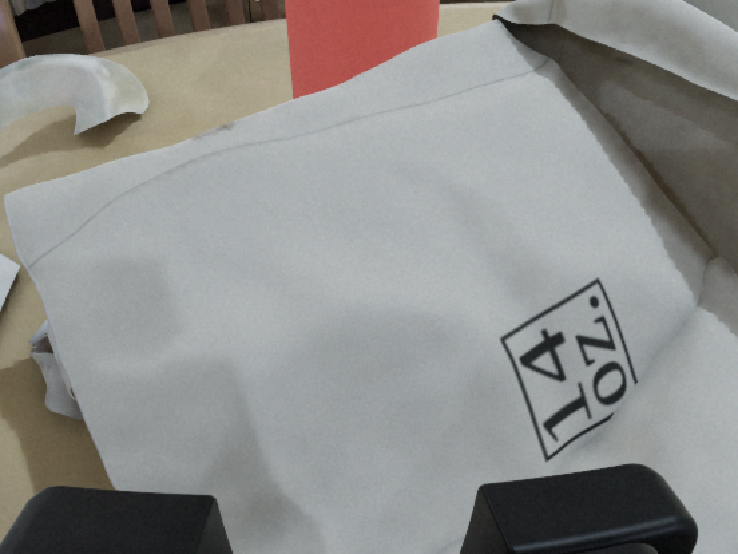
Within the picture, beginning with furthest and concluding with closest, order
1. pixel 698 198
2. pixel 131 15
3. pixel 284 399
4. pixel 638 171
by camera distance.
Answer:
pixel 131 15, pixel 698 198, pixel 638 171, pixel 284 399

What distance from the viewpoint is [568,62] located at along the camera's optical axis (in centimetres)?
30.4

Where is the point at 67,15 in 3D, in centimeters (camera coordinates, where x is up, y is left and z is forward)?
(71.3, 79.9, 124.7)

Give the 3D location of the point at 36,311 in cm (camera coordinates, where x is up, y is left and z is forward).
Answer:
(-2.0, 18.0, 26.8)

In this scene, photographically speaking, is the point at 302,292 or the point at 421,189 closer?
the point at 302,292

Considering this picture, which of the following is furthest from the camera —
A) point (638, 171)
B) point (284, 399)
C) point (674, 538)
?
point (638, 171)

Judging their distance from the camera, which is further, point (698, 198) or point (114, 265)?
point (698, 198)

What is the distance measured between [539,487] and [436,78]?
0.771ft

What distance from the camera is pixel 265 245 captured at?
194 mm

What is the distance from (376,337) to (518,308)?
0.178ft

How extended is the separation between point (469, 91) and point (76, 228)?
0.181 metres

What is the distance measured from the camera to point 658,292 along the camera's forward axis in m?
0.203

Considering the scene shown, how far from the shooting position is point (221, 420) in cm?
16.7

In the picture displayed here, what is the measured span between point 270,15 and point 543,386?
0.614 metres

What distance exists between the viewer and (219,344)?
0.175m

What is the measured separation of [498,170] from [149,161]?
0.455ft

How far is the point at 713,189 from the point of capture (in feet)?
0.835

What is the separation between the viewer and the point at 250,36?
1.523 ft

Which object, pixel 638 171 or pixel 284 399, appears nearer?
pixel 284 399

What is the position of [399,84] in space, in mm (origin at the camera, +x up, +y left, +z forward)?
(88, -15, 248)

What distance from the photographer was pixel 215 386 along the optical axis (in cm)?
17.0

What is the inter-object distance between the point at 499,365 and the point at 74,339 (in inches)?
5.60

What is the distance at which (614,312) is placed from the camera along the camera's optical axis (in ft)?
0.649
